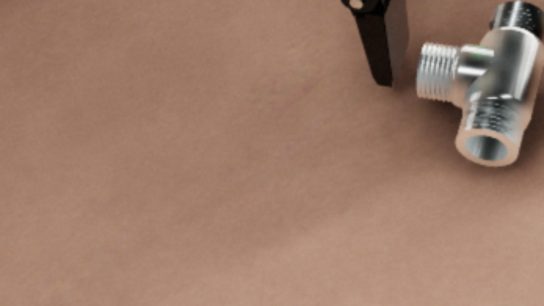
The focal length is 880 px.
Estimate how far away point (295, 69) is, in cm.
32.9
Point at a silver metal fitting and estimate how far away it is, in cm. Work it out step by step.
Position in the image: (482, 71)
Endpoints: (418, 63), (537, 91)
Apparent size = √((537 - 418)² + (91 - 63)²) = 122 px
Real size ≈ 4.0 cm
Depth = focal length · real size / apparent size = 880 · 4.0 / 122 = 28.9 cm
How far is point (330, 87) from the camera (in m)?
0.322
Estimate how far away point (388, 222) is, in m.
0.287
